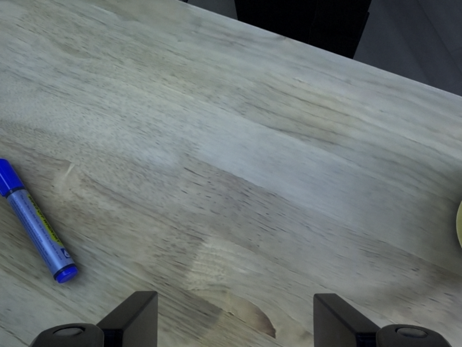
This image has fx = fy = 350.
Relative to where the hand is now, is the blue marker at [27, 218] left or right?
left
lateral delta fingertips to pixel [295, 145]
5.3 centimeters to the right
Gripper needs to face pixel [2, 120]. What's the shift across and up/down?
22.5 centimeters to the left / 12.2 centimeters up
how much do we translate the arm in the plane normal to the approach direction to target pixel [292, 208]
4.8 centimeters to the right / 3.7 centimeters up
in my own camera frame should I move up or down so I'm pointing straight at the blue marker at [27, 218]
up
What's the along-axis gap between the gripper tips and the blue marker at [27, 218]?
18.2 centimeters
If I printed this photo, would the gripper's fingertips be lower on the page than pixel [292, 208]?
yes
